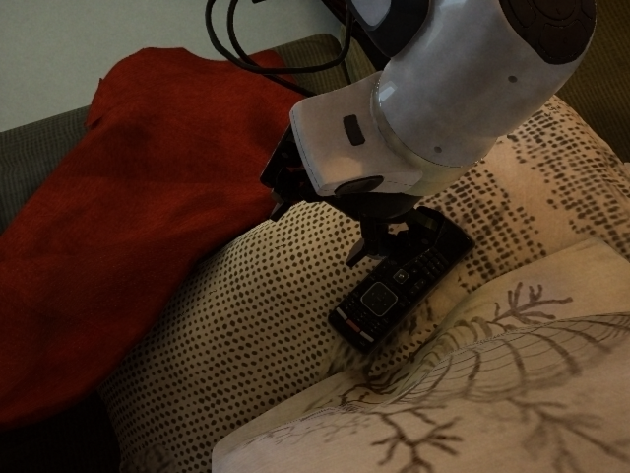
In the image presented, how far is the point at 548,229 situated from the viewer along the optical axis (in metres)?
0.91

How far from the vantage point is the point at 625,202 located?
924 mm

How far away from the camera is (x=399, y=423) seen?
599 mm

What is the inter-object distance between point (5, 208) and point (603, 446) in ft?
2.74

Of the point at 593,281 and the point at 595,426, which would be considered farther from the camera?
the point at 593,281

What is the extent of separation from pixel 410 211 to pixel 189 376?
0.947 feet

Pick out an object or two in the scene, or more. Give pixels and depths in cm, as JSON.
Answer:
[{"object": "black tv remote control", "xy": [346, 322], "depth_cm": 87.7}]

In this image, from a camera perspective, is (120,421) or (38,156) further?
(38,156)

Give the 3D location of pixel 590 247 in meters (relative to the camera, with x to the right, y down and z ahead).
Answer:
(0.250, 0.010, 0.883)

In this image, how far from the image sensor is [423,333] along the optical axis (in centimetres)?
88.7

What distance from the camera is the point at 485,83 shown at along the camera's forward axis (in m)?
0.54

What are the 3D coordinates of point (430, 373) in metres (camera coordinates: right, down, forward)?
(0.079, 0.093, 0.661)

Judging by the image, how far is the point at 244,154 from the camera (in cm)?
109.8

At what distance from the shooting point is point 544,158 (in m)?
0.95

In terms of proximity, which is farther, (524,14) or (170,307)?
(170,307)

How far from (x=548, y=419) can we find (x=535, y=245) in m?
0.36

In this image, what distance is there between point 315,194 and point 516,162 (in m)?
0.28

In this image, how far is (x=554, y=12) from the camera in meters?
0.53
